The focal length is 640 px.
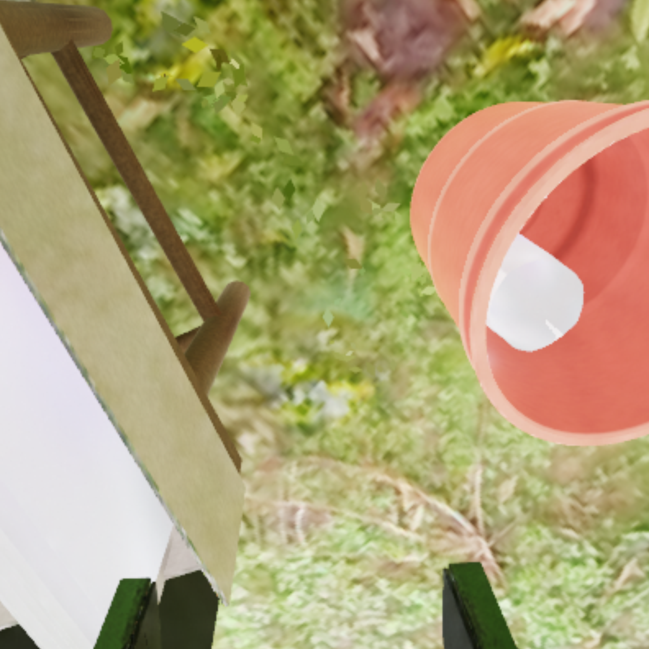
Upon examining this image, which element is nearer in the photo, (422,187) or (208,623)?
(208,623)

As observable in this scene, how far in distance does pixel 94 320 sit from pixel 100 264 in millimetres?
36

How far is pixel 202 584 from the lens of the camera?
0.583m

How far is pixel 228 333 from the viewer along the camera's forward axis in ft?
1.793

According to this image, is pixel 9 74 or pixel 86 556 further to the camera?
pixel 9 74

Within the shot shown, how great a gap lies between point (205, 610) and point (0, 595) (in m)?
0.409

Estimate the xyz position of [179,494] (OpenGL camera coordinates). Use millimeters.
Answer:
(-63, -74, -268)

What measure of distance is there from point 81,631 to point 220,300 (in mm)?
437

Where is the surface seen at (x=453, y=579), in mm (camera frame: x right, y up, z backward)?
(28, -56, -136)

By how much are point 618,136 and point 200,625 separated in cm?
50.7

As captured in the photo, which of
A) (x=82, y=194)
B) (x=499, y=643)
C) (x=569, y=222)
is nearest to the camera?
(x=499, y=643)

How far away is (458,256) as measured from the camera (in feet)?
1.756

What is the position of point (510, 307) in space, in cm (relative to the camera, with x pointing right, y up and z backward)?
(20.1, 1.7, -70.5)

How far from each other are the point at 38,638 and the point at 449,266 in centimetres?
43.4

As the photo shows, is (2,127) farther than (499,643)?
Yes

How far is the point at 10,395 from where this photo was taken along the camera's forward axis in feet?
0.648

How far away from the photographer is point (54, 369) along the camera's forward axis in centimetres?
22.6

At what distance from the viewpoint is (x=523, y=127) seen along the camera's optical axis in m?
0.548

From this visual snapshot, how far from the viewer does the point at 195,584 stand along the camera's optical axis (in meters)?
0.571

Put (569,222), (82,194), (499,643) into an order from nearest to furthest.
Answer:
(499,643)
(82,194)
(569,222)

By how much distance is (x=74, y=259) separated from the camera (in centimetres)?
25.4

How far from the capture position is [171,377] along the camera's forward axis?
308 millimetres

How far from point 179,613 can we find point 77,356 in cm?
37.8
